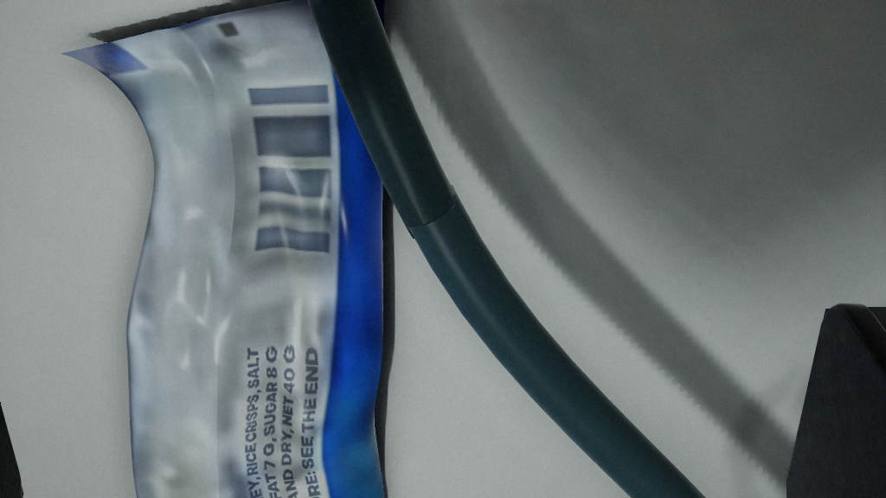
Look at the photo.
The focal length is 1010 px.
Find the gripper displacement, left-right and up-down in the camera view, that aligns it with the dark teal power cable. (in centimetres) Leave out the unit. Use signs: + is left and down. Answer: (0.5, -0.6)
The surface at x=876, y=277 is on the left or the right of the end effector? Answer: right
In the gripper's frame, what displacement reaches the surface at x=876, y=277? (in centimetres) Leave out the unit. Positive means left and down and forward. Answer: (-7.9, 3.9, 8.3)
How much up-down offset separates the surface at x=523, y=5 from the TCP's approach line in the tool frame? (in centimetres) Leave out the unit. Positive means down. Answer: -0.9
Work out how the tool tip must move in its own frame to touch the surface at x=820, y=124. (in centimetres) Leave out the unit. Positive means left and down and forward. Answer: (-6.5, 1.0, 8.2)
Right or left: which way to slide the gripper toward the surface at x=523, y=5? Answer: right
